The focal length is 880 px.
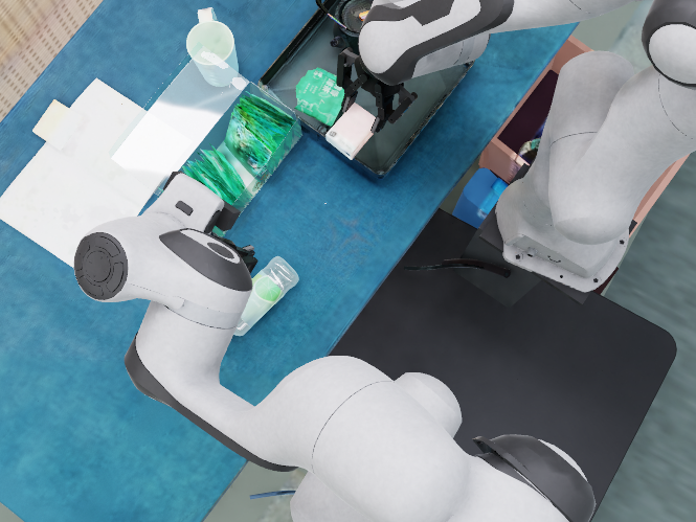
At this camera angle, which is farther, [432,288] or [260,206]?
[432,288]

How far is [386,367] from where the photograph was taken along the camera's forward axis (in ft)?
6.552

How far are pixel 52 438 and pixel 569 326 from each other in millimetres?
1175

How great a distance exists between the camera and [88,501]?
1390 mm

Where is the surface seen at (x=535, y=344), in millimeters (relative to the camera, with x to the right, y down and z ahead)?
(428, 192, 2012)

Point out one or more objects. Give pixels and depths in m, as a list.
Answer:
- green tea sachet [311,94]: 1.535 m
- black teapot [341,43]: 1.525 m

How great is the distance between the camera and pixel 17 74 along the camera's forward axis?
2.077 m

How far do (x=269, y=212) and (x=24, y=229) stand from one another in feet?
1.381

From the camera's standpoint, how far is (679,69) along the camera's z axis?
837mm

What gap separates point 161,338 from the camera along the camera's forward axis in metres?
0.902

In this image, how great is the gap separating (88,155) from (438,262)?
34.33 inches

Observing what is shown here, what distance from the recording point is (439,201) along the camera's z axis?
1.507 metres

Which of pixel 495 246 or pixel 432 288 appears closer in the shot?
pixel 495 246

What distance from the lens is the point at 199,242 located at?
35.92 inches

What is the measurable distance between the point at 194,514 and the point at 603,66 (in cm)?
90.5

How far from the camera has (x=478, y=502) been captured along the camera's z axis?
726 mm

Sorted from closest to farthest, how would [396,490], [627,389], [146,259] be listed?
[396,490] → [146,259] → [627,389]

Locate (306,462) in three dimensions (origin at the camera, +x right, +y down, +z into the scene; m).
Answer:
(-0.037, 0.177, 0.760)
